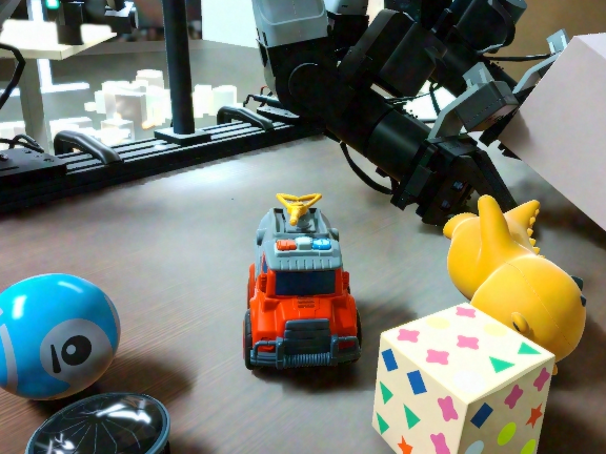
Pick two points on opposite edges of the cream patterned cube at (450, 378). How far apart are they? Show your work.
True size ≈ 7.8 cm
Endpoints: (376, 378), (551, 378)
Apparent size = 551 - 376 = 175 px
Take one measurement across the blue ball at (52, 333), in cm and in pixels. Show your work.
True size ≈ 5.9 cm
Endpoints: (52, 273), (52, 400)
Apparent size = 400 - 273 = 127 px
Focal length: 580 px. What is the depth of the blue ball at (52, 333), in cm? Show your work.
Distance from the camera = focal length · true size / apparent size = 580 · 5.9 / 127 = 26.9 cm
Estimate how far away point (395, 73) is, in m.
0.526
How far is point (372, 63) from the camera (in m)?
0.525
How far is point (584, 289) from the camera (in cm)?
44.5
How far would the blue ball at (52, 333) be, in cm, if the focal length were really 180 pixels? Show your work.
Distance from the camera = focal length · true size / apparent size = 180 · 5.9 / 127 = 8.4 cm
